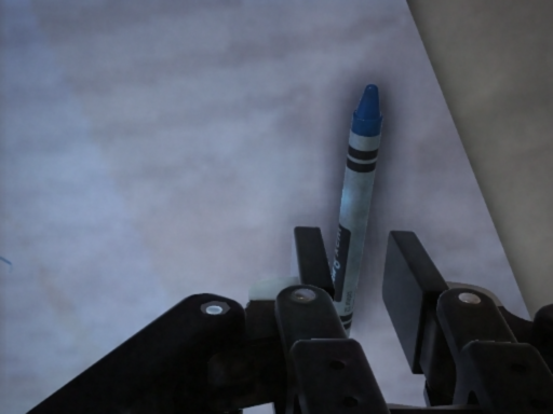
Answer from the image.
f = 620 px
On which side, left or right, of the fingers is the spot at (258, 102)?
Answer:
Left
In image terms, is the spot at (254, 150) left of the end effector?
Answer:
Yes
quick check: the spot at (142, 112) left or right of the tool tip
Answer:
Left
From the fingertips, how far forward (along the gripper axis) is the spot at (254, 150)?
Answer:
Around 1.0 cm
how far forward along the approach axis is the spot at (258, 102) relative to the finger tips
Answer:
Around 0.7 cm
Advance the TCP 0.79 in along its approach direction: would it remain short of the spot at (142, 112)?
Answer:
No
